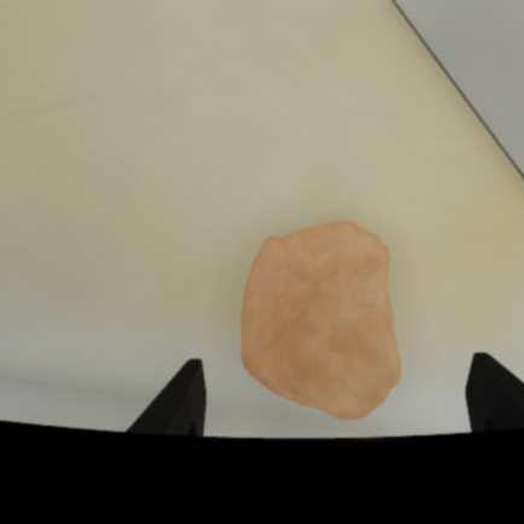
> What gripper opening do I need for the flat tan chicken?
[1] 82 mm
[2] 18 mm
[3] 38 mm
[3]
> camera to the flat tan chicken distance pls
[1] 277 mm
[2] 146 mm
[2]
